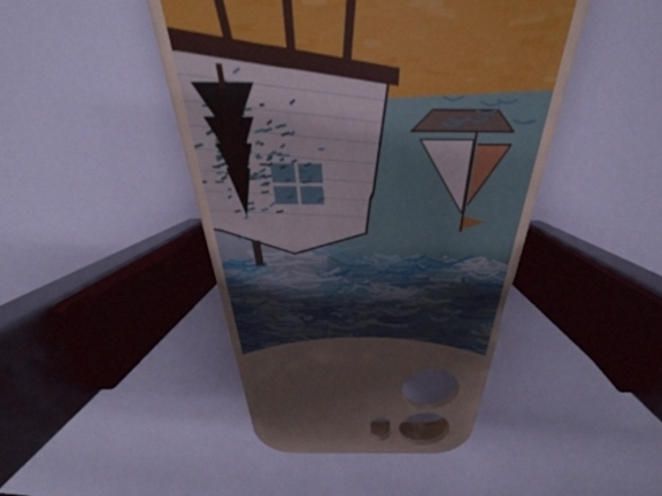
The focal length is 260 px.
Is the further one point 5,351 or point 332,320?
point 332,320

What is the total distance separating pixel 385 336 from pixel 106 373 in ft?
0.193

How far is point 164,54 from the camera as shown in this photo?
0.053m

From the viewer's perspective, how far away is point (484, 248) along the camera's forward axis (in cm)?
6.0

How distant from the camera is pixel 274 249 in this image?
0.067 meters

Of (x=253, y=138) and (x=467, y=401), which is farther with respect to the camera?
(x=467, y=401)

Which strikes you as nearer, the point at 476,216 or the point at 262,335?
the point at 476,216

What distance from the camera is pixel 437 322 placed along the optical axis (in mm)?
70

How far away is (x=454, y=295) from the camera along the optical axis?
66 millimetres

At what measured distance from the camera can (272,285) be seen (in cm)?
7.1

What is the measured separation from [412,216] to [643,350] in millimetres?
44

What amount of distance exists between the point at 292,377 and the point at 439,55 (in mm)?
90

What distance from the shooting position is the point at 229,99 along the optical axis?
0.179 feet

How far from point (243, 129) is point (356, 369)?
0.070 meters

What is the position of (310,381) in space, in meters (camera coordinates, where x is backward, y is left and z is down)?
(-0.082, 0.005, 0.042)

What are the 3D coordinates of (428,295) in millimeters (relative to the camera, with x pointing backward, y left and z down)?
(-67, -27, 13)

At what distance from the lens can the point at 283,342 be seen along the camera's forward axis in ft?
0.257
